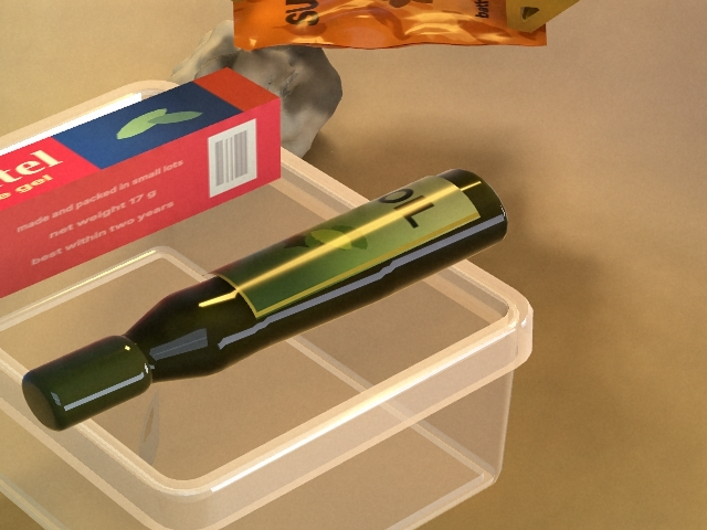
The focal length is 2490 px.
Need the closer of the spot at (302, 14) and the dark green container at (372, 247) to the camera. dark green container at (372, 247)
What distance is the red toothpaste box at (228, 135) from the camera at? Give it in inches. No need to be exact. 22
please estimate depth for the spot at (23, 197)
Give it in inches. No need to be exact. 21
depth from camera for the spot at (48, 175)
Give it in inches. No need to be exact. 21
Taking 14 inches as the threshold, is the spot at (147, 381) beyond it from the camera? Yes
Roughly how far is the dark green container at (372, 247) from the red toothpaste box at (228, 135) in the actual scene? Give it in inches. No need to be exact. 2
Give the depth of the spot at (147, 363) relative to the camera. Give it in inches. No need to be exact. 20
